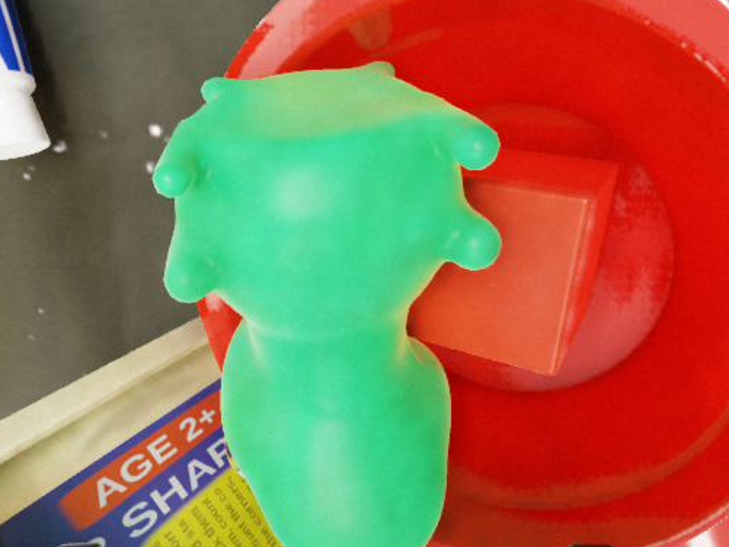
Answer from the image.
As far as I can tell, the green toy at <283, 227> is 10.7 cm from the camera.
In the real scene, pixel <331, 214> and the green toy at <283, 227> are separated by 0.9 cm, point to point.
Measured in 3D, the distance from pixel <320, 297> to pixel <355, 258> is 1.1 cm.
From where the picture was taken, pixel <325, 252> is about 10.9 cm away.
Between pixel <331, 214> and pixel <31, 530>, the one lying at greater depth is pixel <31, 530>.
Pixel <18, 418> sits 16.1 cm from the camera.
